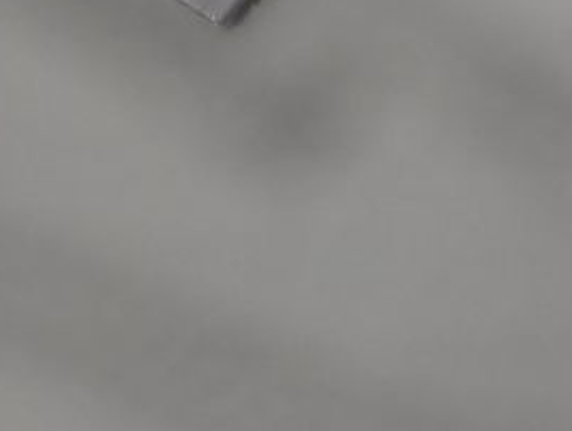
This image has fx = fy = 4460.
[request] So how far away from us is the point at x=232, y=397 in this picture? (Unit: centimeters)
[reply] 47.3
[request] What depth would a depth sensor at the camera report for the point at x=243, y=20? (Unit: centimeters)
[reply] 48.6
[request] Based on this photo, what's the distance between the point at x=215, y=101 and the point at x=28, y=288? (Unit: centimeters)
[reply] 2.9
[request] what is distance of the point at x=215, y=101 to the camera
(Unit: centimeters)
[reply] 48.4
[request] Depth to the point at x=343, y=301, please. (Unit: centimeters)
[reply] 47.3
[request] How much distance lies between the point at x=118, y=344 and the point at x=343, y=301, point to point? (Unit: centimeters)
[reply] 2.5
[request] Quick one: depth of the point at x=523, y=301? (Unit: centimeters)
[reply] 46.6
[request] Depth reading at the point at x=28, y=288? (Unit: centimeters)
[reply] 48.4
